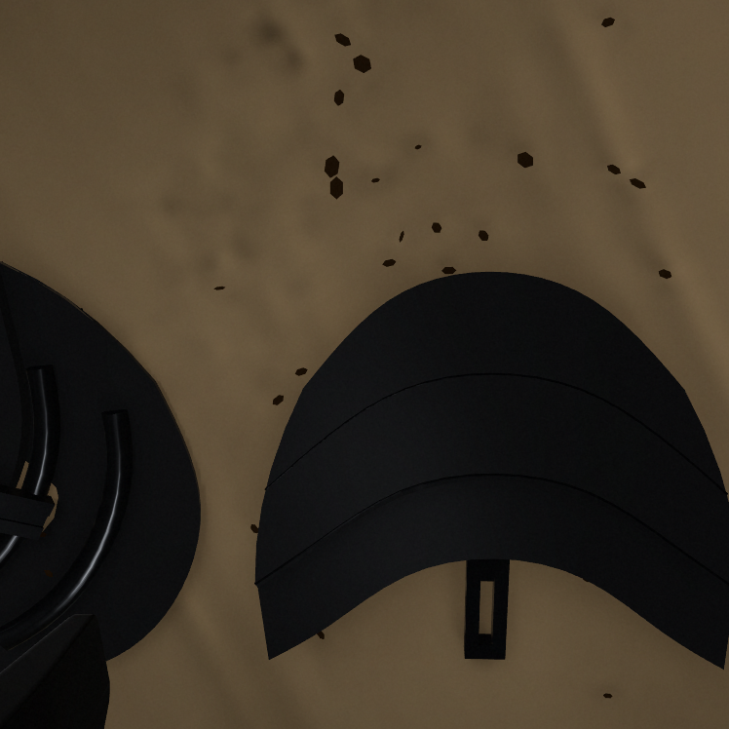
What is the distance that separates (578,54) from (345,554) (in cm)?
9.1

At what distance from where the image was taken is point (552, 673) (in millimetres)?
162

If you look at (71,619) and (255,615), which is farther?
(255,615)

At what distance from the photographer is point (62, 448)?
6.16 inches

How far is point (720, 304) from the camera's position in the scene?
15.3cm

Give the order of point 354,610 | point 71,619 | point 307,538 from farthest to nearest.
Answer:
point 354,610 → point 307,538 → point 71,619

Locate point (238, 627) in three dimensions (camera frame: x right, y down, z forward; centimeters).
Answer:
(-2.3, 4.8, 16.1)

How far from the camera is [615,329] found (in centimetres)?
14.5

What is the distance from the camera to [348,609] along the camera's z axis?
0.460ft

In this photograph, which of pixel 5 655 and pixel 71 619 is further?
pixel 5 655

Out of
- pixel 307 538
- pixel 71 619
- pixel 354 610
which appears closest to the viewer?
pixel 71 619

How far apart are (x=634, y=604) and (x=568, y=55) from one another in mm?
90

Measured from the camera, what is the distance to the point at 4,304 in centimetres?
14.9

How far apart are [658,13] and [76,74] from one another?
0.098 meters

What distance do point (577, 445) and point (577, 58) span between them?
65mm

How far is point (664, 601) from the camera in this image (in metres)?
0.138

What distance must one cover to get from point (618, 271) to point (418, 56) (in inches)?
1.97

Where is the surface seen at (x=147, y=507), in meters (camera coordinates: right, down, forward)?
(-0.038, 0.025, 0.157)

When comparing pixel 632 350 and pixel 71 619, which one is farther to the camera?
pixel 632 350

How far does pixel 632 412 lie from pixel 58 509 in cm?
10.1

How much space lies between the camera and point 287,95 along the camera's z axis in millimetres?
150

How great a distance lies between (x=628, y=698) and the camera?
0.163 m

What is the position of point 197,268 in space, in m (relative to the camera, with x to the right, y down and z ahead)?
(-0.029, -0.017, 0.153)
